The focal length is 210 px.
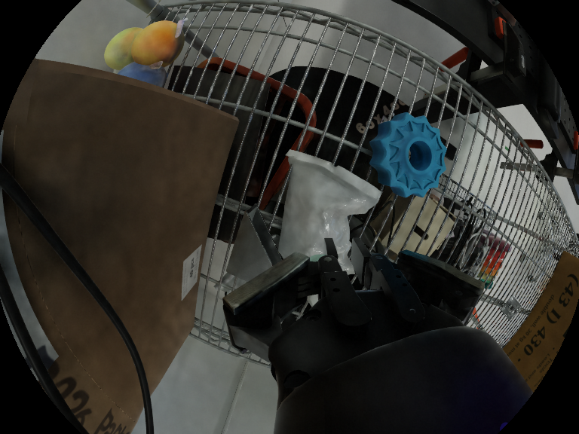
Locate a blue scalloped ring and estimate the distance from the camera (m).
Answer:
(387,146), 0.161 m

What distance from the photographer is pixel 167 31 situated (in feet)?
0.435

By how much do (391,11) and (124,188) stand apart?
131.4cm

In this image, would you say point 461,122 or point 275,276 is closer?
point 275,276

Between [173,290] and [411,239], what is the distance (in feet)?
1.545

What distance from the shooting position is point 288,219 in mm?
219

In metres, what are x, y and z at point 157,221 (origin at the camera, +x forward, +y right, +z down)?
(0.129, -0.095, 0.004)

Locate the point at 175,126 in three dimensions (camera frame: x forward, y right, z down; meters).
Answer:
(0.110, -0.073, -0.057)

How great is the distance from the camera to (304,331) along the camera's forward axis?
7.0cm

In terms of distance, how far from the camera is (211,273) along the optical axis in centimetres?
110.4

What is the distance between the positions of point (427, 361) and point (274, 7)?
3.534 feet

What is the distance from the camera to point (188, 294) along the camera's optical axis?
0.234 m

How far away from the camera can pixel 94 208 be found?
65 mm

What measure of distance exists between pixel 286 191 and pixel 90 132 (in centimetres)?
34.0

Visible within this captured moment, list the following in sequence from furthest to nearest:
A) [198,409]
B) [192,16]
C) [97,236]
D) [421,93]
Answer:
[421,93] → [198,409] → [192,16] → [97,236]

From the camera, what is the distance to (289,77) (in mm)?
486

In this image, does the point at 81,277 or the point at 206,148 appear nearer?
the point at 81,277

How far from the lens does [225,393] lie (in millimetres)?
629
